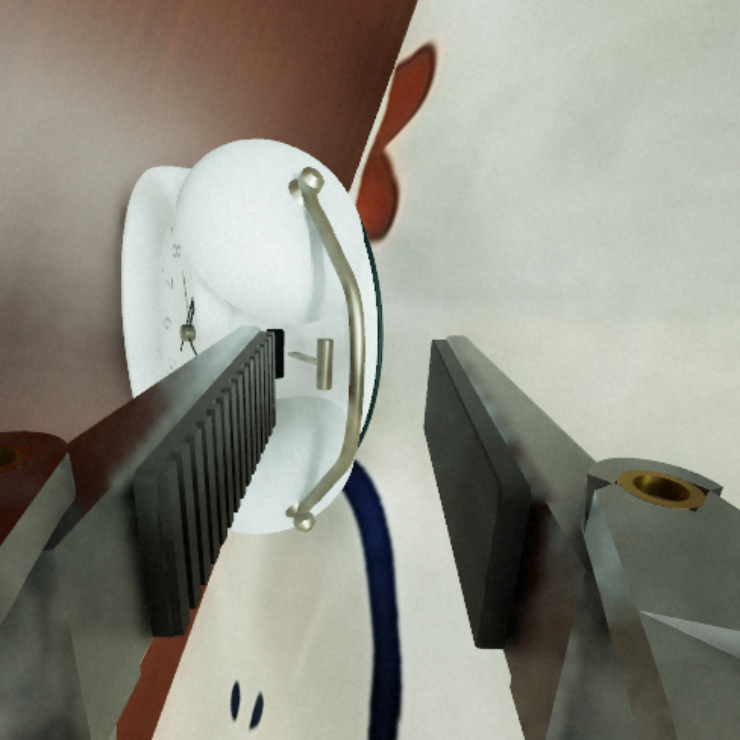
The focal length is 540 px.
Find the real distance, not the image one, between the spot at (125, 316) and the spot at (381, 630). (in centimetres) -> 16
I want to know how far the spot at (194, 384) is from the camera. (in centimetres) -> 7
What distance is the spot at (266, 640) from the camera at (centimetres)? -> 19
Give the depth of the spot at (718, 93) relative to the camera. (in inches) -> 5
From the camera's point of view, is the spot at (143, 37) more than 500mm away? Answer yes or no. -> no
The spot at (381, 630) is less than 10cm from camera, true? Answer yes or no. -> no
